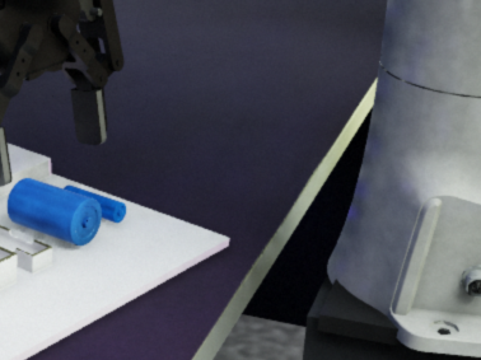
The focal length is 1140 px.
The longest visible dimension of the large blue cylinder near column 47, row 218 is 2.6 inches.
The physical width of the large blue cylinder near column 47, row 218 comes out to 1.3 inches.
